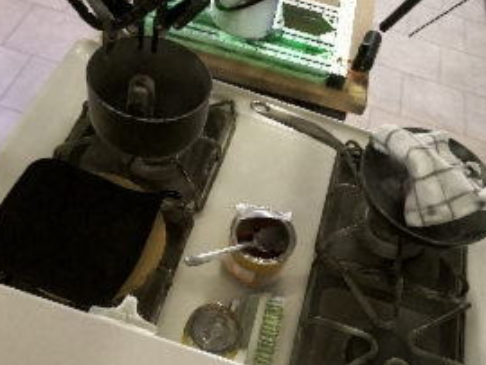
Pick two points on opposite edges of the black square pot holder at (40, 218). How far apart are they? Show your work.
Actual span ≈ 18.2 cm
Edges: (16, 183), (137, 264)
Span in the image = √((137 − 16)² + (264 − 183)²) = 146 px
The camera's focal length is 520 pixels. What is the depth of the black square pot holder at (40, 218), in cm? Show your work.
Depth = focal length × actual span / span in the image = 520 × 18.2 / 146 = 64.8 cm
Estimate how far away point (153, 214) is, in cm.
65.0
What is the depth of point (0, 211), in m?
0.615
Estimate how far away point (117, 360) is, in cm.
32.7
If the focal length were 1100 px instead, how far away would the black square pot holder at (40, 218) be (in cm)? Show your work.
Depth = focal length × actual span / span in the image = 1100 × 18.2 / 146 = 137.1 cm
